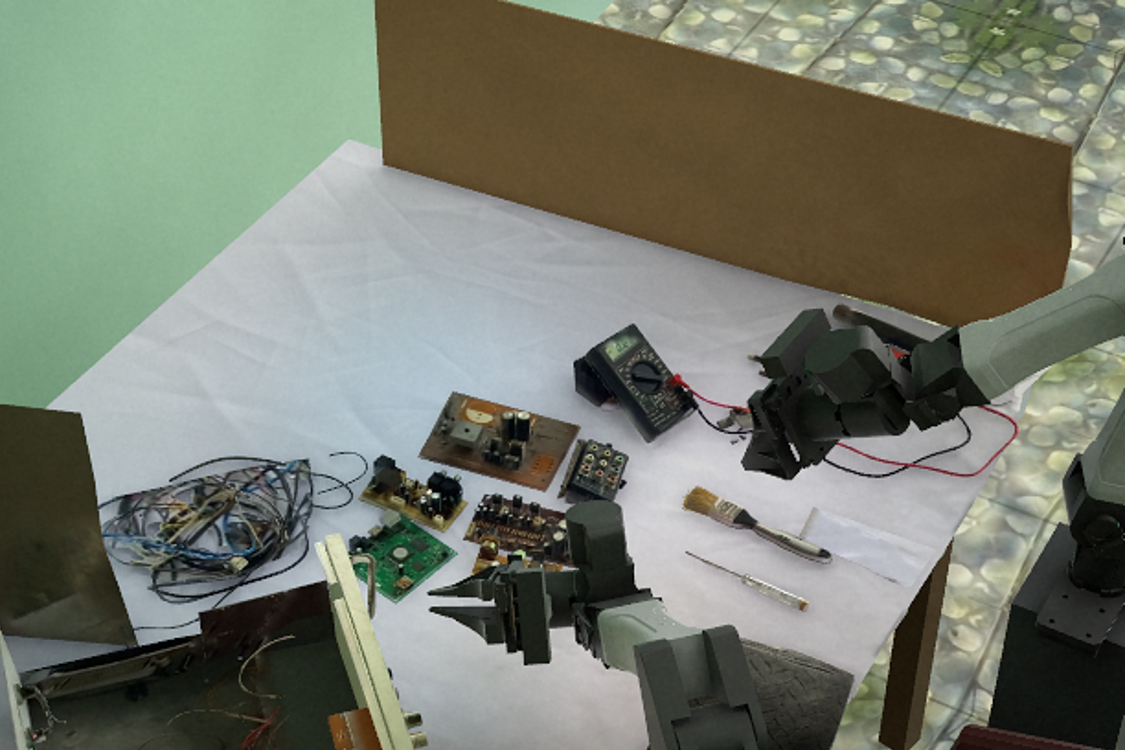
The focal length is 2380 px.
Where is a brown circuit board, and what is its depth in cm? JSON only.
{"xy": [497, 447], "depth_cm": 270.9}
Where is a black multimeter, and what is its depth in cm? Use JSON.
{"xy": [627, 355], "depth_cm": 274.0}
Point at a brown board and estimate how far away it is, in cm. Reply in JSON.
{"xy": [855, 171], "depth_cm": 278.3}
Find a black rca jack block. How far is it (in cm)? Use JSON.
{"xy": [594, 471], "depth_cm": 266.5}
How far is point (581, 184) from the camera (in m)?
2.997
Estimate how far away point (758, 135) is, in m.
2.817
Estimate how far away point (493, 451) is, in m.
2.710
